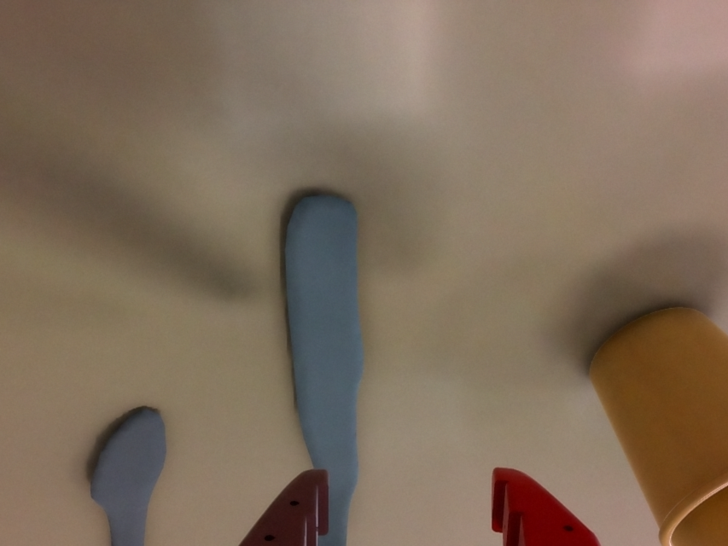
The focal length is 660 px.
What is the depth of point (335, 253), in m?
0.137
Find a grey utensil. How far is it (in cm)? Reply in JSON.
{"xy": [320, 236], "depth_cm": 13.3}
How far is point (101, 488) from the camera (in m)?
0.171
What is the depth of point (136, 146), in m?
0.115
